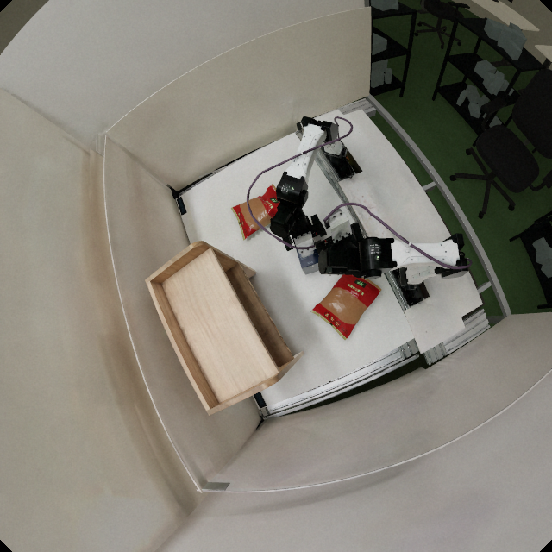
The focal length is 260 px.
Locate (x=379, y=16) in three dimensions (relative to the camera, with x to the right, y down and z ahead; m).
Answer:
(0.669, -1.669, 1.006)

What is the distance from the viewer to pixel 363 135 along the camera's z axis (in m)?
1.094

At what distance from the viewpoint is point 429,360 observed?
89.0 centimetres

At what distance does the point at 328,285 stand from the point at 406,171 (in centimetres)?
63.8

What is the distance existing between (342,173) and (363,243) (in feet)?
2.182

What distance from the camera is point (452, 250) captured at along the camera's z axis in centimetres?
50.8

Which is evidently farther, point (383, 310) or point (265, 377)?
point (383, 310)

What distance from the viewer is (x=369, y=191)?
3.439 ft

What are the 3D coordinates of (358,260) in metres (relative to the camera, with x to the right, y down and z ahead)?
(0.186, -0.034, 0.575)

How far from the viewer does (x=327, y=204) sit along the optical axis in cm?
108.6

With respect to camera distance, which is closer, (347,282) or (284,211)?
(284,211)

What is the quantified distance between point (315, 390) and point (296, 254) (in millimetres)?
564

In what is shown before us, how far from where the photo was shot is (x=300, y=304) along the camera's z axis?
1047 millimetres

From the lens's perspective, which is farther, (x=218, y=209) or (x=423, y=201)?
(x=218, y=209)

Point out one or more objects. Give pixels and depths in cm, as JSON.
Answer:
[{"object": "red food bag", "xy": [348, 304], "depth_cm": 94.8}, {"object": "light wooden shelf", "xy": [253, 359], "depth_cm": 61.9}]

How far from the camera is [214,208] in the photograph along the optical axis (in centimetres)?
121.0

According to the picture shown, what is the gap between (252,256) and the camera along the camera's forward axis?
3.695ft

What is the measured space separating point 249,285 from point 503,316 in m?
1.137
